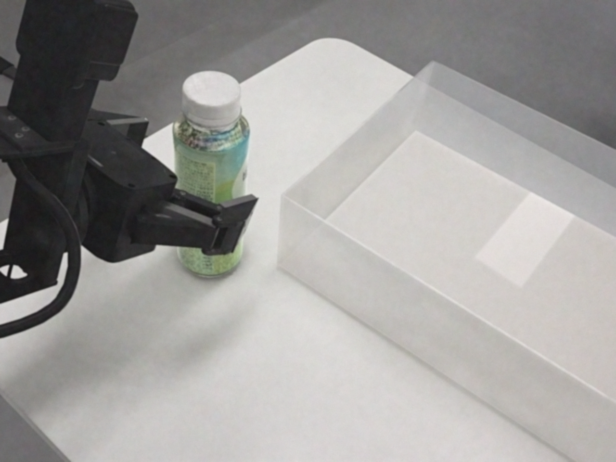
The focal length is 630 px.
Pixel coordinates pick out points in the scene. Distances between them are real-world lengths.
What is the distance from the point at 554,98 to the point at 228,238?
2.032 meters

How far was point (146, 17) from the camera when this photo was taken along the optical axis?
219.9 cm

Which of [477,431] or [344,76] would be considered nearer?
[477,431]

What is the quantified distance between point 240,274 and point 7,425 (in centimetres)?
91.5

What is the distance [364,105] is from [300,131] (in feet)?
0.311

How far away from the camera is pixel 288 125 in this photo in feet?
2.283

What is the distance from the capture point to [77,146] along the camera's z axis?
0.332m

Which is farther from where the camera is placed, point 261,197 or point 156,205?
point 261,197

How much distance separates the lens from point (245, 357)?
50.1cm

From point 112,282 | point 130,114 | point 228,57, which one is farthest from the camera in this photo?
point 228,57

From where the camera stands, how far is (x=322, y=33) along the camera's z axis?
7.419 ft

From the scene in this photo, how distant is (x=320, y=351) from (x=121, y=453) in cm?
16.9

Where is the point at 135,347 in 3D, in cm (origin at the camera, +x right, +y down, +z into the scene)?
(-13.6, 9.2, 49.5)

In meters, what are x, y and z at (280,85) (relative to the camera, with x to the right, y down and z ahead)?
(-0.032, -0.172, 0.743)

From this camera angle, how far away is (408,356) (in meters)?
0.521

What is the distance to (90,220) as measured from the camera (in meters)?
0.372

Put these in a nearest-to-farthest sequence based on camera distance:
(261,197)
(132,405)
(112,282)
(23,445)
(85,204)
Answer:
(85,204) → (132,405) → (112,282) → (261,197) → (23,445)

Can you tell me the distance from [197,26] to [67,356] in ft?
6.266

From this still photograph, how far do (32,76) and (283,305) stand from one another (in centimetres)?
28.9

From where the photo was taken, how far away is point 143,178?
0.373 metres

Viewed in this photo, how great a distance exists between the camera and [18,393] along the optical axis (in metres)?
0.459

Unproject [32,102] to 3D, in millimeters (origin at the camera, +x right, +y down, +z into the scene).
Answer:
(-139, -65, 318)

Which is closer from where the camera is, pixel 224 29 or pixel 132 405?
pixel 132 405
